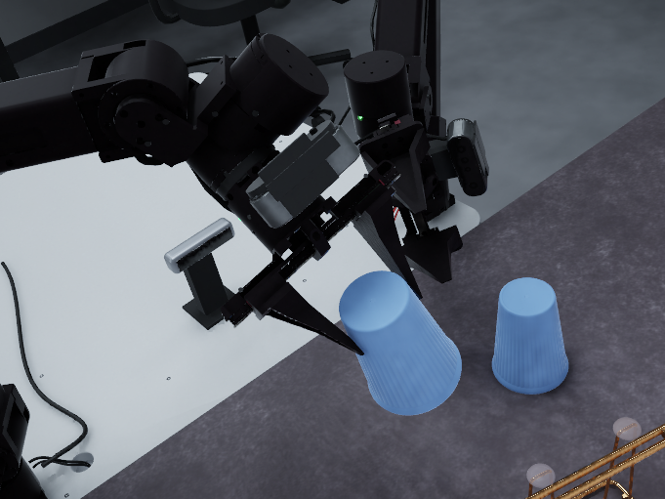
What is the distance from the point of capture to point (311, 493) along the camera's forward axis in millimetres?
823

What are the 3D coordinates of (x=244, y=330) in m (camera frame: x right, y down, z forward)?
(-0.107, 0.099, 1.020)

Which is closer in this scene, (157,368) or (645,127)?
(157,368)

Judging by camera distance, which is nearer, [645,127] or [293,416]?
[293,416]

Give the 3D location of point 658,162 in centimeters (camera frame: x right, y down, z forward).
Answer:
(43.2, -11.5, 110.6)

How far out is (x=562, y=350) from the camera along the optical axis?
2.810ft

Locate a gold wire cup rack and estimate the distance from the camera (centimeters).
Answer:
(630, 430), 64.6 centimeters

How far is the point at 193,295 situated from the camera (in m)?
1.036

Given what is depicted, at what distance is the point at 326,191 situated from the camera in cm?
120.1

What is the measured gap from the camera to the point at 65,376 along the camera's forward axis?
3.333ft

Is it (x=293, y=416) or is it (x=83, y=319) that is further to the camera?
(x=83, y=319)

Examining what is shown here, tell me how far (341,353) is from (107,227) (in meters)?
0.465

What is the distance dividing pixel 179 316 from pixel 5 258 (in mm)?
332

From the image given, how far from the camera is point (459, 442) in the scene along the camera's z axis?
836 millimetres

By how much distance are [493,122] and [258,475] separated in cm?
191.0

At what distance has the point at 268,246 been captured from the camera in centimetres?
61.7

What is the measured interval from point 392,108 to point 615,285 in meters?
0.348

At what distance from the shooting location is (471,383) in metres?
0.889

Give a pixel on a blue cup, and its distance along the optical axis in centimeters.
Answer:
[528,317], 80.7 centimeters
